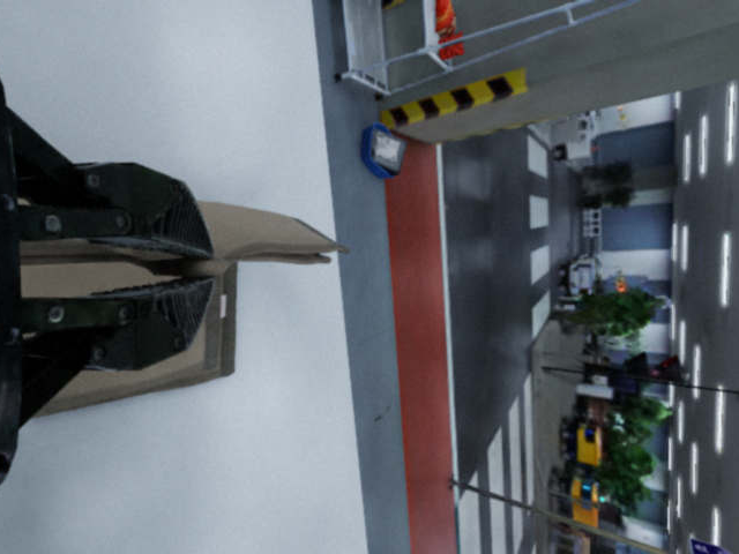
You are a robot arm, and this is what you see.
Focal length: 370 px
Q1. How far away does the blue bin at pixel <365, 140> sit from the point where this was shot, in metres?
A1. Its depth is about 1.993m.

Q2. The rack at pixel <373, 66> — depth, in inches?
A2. 68.1in from the camera.

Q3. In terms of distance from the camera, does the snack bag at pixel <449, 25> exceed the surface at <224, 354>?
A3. yep

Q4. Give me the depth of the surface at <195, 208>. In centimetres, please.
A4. I'd say 16.3cm.

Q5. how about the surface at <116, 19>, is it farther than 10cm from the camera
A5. yep

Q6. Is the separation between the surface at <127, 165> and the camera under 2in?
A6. nope

